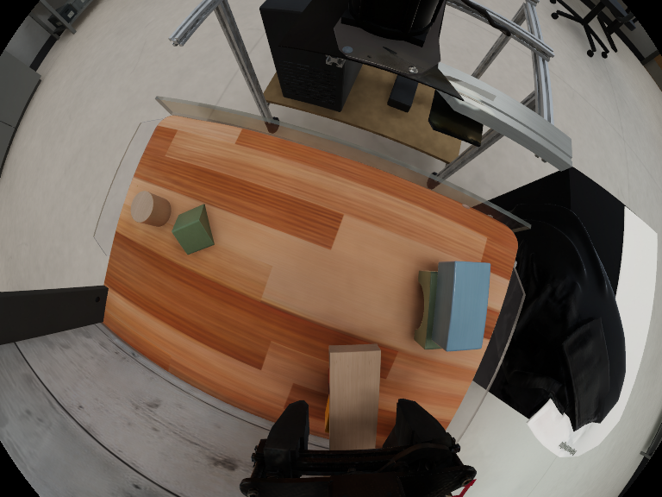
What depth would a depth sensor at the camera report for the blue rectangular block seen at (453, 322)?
about 15.3cm
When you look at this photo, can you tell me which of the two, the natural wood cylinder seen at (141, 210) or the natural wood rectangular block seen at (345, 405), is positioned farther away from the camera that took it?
the natural wood cylinder
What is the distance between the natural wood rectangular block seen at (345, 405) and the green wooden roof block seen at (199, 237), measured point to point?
about 17.1cm
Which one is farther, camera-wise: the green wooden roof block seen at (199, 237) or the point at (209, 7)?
the point at (209, 7)
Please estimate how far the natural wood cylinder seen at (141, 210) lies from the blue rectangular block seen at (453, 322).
about 25.8cm
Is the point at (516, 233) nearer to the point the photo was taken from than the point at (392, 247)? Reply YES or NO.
NO
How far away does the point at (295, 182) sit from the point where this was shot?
about 21.8cm
